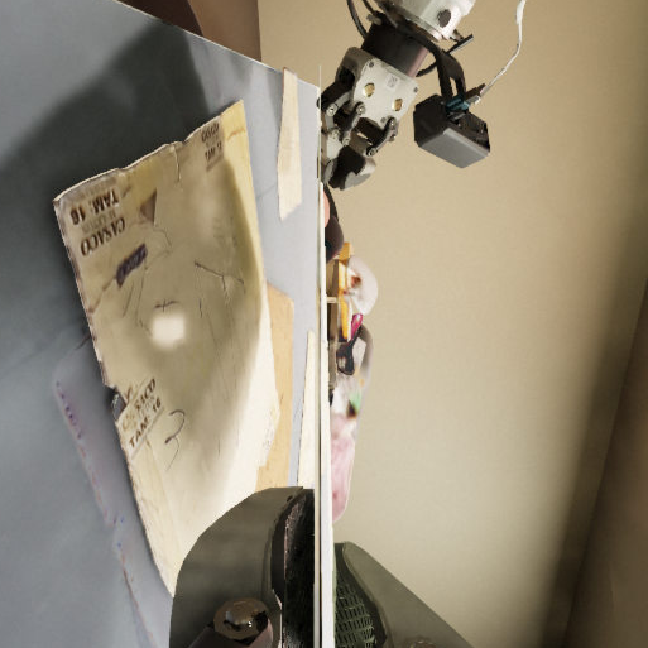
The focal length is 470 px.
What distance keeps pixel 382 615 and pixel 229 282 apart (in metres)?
0.223

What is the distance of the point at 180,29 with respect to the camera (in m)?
0.221

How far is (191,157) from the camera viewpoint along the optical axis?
0.751 ft

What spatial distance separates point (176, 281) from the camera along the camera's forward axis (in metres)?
0.217

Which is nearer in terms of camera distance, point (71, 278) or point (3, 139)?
point (3, 139)

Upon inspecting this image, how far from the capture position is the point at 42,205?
0.439 feet

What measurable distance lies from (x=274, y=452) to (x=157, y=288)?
28.0 cm

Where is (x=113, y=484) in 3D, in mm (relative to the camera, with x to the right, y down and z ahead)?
(-81, 61, 177)

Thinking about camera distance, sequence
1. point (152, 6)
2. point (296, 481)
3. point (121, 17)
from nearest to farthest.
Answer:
1. point (121, 17)
2. point (296, 481)
3. point (152, 6)

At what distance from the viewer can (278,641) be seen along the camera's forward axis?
79 millimetres

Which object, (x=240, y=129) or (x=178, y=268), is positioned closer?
(x=178, y=268)

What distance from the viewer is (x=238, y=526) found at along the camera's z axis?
0.093m

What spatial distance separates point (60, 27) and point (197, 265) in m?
0.121

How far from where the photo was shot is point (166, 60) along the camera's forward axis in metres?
0.208

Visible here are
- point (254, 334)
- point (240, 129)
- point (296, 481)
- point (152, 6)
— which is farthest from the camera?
point (152, 6)

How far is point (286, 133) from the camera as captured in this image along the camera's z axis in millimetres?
464

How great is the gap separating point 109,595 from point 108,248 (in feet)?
0.427

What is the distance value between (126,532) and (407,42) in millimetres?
412

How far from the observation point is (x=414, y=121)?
375 millimetres

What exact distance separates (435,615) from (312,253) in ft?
1.954

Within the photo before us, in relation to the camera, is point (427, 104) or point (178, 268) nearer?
point (178, 268)

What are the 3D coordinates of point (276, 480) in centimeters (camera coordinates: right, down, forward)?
(-4.8, 14.8, 45.3)

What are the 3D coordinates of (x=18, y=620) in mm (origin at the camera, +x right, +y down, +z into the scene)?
(-87, 83, 132)
